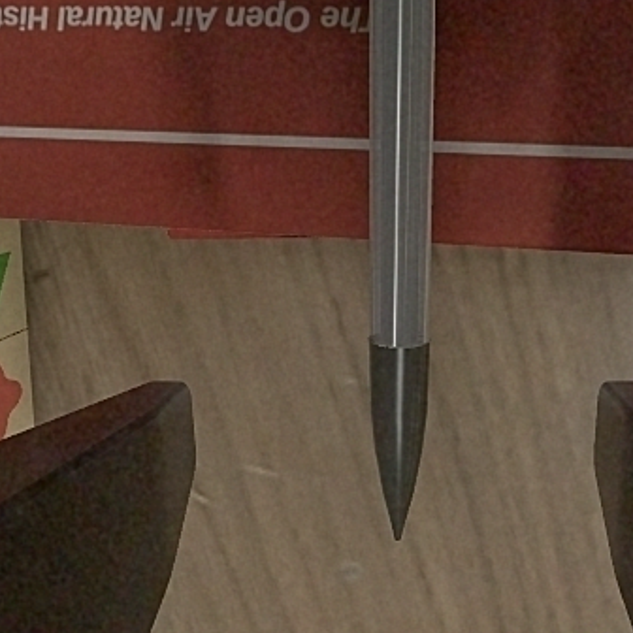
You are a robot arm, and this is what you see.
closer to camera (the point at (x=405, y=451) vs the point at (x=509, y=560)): the point at (x=405, y=451)
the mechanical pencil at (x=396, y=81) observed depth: 12.4 centimetres
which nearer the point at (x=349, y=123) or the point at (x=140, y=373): the point at (x=349, y=123)
